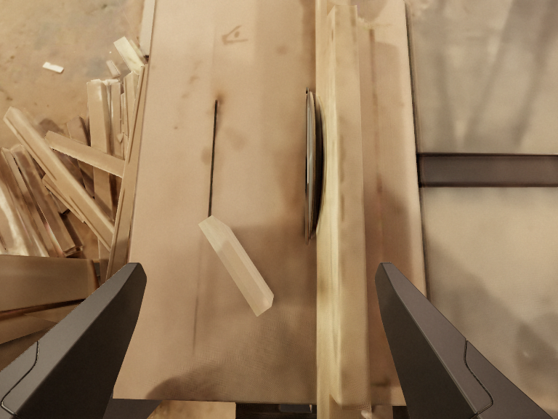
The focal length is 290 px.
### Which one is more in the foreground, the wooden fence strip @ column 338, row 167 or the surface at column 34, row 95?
The wooden fence strip @ column 338, row 167 is nearer.

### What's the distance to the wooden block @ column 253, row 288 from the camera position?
Depth: 0.272 meters.

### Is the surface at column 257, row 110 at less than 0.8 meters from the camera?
Yes.

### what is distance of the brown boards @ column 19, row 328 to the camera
I'd estimate 0.714 meters.

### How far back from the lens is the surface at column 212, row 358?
About 0.352 meters.

